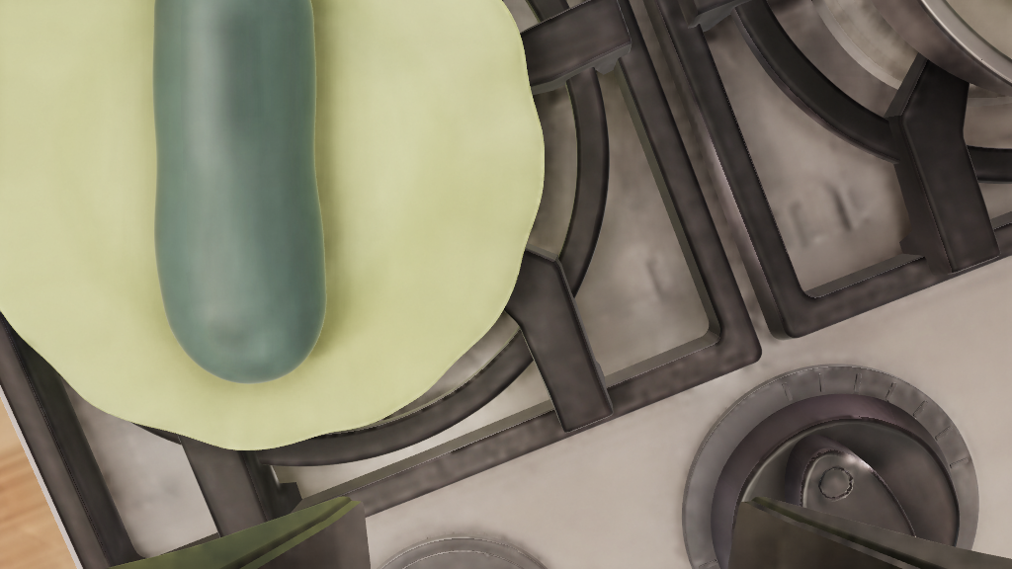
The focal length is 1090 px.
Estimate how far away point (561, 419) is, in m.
0.20
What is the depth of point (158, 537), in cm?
21.8
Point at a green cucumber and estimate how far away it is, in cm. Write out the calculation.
Pixel: (244, 322)
Edge pixels: (155, 194), (317, 187)
Apparent span = √((317 − 155)² + (194 − 187)²) = 162 px
Actual span ≈ 2.5 cm
Distance = focal length × actual span / apparent span = 1090 × 2.5 / 162 = 16.8 cm
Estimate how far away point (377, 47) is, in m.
0.18
